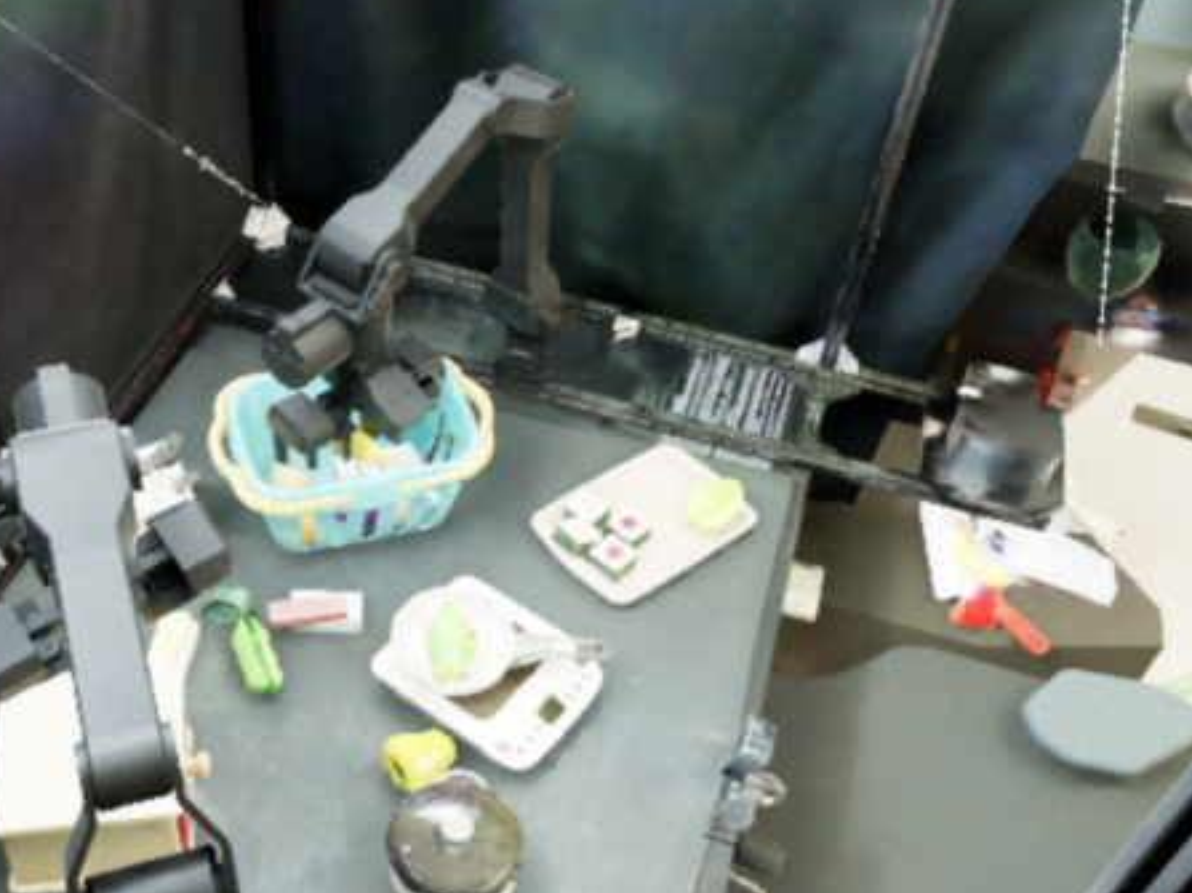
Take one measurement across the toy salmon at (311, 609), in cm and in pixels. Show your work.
Physical span: about 7.5 cm
Opposite edges: (269, 615), (346, 605)
Apparent span = sqrt((346 - 269)^2 + (615 - 605)^2) = 78 px
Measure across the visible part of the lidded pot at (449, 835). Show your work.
Physical span: about 11.3 cm
Opposite edges: (387, 842), (525, 842)
Apparent span = 525 - 387 = 138 px
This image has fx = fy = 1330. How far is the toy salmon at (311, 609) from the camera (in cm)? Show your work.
Depth = focal length * physical span / apparent span = 1330 * 7.5 / 78 = 127.9 cm
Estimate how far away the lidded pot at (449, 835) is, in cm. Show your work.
Depth = focal length * physical span / apparent span = 1330 * 11.3 / 138 = 108.9 cm
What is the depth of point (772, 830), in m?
1.446
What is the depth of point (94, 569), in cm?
72.3
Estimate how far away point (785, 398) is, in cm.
161.6
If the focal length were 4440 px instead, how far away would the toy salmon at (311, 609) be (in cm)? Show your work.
Depth = focal length * physical span / apparent span = 4440 * 7.5 / 78 = 426.9 cm
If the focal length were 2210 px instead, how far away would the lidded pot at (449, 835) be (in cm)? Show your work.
Depth = focal length * physical span / apparent span = 2210 * 11.3 / 138 = 181.0 cm
